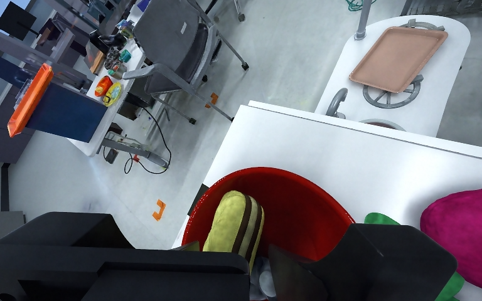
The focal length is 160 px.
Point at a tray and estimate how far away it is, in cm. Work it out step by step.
Location: (402, 62)
Endpoints: (377, 39), (419, 72)
Apparent size = sqrt((419 - 377)**2 + (72 - 39)**2) = 53 px
Real size ~ 16.8 cm
Distance from the camera = focal length * real size / apparent size = 160 * 16.8 / 53 = 50.7 cm
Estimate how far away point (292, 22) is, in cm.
129.6
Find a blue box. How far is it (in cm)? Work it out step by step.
Location: (78, 117)
Endpoints: (58, 135), (78, 91)
Apparent size = sqrt((78 - 58)**2 + (135 - 91)**2) = 48 px
Real size ~ 27.0 cm
Distance from the camera = focal length * real size / apparent size = 160 * 27.0 / 48 = 90.0 cm
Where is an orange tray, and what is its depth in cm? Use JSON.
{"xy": [36, 86], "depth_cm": 93.6}
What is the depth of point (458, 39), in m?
0.444
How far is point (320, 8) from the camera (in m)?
1.214
